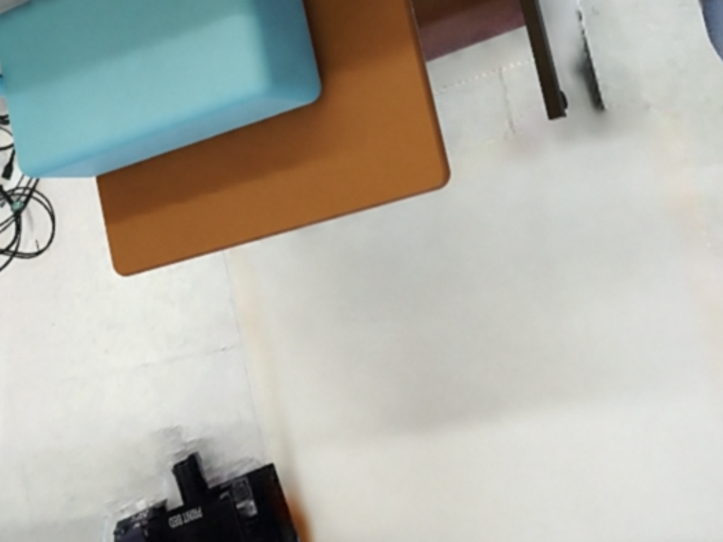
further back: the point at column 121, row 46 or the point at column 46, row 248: point at column 46, row 248
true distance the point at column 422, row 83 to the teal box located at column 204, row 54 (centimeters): 26
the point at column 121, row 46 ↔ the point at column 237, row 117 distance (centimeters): 16
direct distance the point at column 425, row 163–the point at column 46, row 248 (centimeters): 139
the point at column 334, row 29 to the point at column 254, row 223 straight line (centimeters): 27
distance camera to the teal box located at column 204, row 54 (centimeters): 124
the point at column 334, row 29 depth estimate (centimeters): 131
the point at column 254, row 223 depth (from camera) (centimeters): 139
